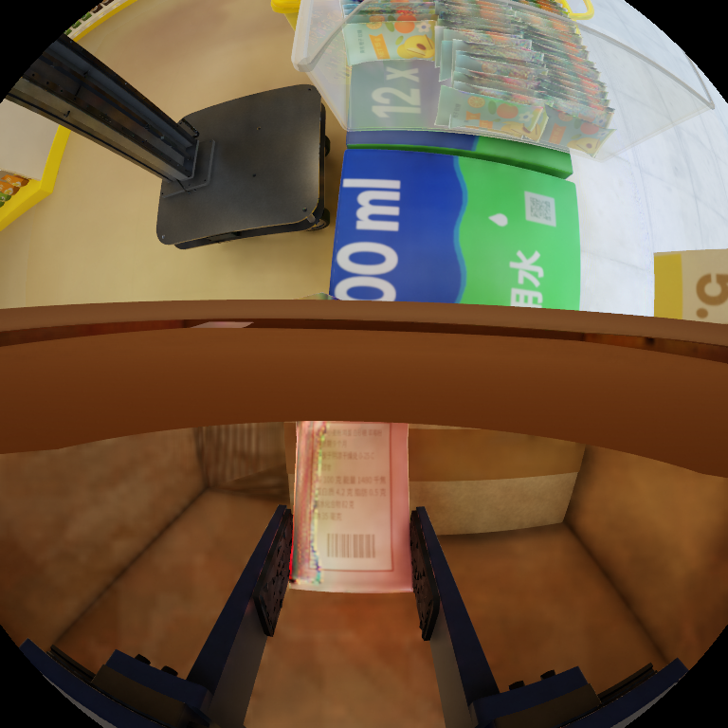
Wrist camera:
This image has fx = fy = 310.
Q: How far does the point at (x=439, y=674) lie from the point of view of this shot?
A: Estimated at 55 mm.
Q: Say the depth of the flat pink packet located at (x=352, y=547).
A: Its depth is about 106 mm.
Q: Tell me if the point at (x=135, y=146) is nearer to the camera than 300 mm. Reply YES or NO.
A: NO
